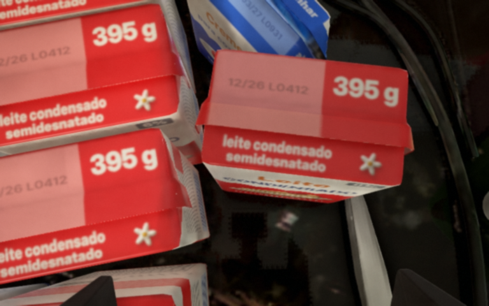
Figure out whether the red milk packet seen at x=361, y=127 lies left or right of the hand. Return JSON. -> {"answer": "right"}
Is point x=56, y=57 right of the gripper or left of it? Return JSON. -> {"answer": "left"}
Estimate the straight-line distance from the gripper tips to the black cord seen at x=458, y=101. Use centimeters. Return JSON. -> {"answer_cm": 20.0}
